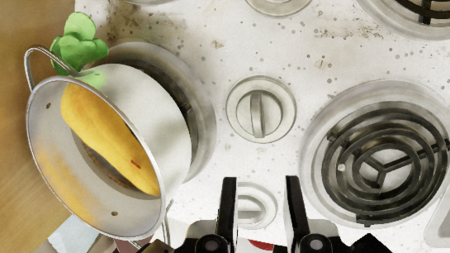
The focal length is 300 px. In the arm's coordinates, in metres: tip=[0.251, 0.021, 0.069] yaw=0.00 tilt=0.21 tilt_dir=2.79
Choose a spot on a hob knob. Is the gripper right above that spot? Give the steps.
Hob knob: pixel (261, 112)
Where the gripper would land: (278, 127)
Error right in the picture ~ -0.012 m
Error up in the picture ~ 0.014 m
Picture right, in the arm's axes = (cos(yaw), sin(yaw)) = (cos(0.00), sin(0.00)) = (1.000, 0.000)
Picture up, in the arm's axes = (-sin(yaw), cos(yaw)) = (0.000, 1.000)
Move = error right * picture right + error up * picture up = -0.012 * (1.000, 0.000) + 0.014 * (0.000, 1.000) = (-0.012, 0.014) m
New position = tip + move = (0.251, 0.021) + (-0.012, 0.014) = (0.239, 0.035) m
Length of the move = sqrt((-0.012)**2 + 0.014**2) = 0.018 m
Lined up (within 0.02 m)? 0.018 < 0.02, so yes
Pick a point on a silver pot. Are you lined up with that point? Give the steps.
Silver pot: pixel (58, 165)
Where the gripper would land: (278, 127)
Error right in the picture ~ -0.177 m
Error up in the picture ~ -0.035 m
Picture right, in the arm's axes = (cos(yaw), sin(yaw)) = (cos(0.00), sin(0.00)) = (1.000, 0.000)
Picture up, in the arm's axes = (-sin(yaw), cos(yaw)) = (0.000, 1.000)
Move = error right * picture right + error up * picture up = -0.177 * (1.000, 0.000) + (-0.035) * (0.000, 1.000) = (-0.177, -0.035) m
New position = tip + move = (0.251, 0.021) + (-0.177, -0.035) = (0.074, -0.014) m
Length of the move = sqrt((-0.177)**2 + (-0.035)**2) = 0.180 m
Lined up (within 0.02 m)? 0.180 >= 0.02, so no
